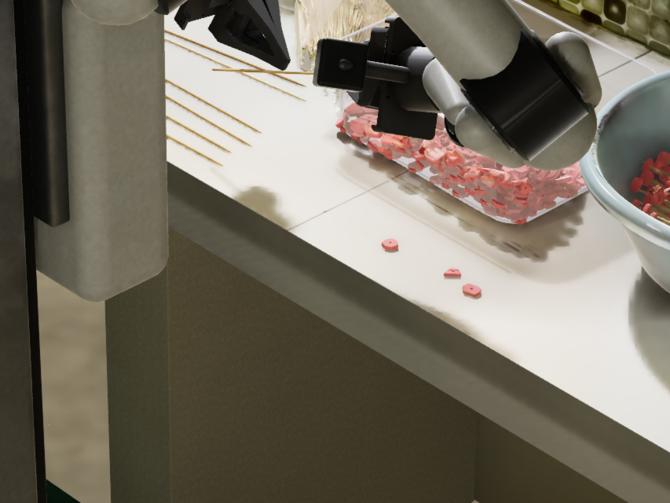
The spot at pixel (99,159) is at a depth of 2.35 m.
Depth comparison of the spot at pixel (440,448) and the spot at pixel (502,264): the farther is the spot at pixel (440,448).
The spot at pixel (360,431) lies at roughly 3.36 m from the camera.
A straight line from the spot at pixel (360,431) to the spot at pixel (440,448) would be 0.16 m long.
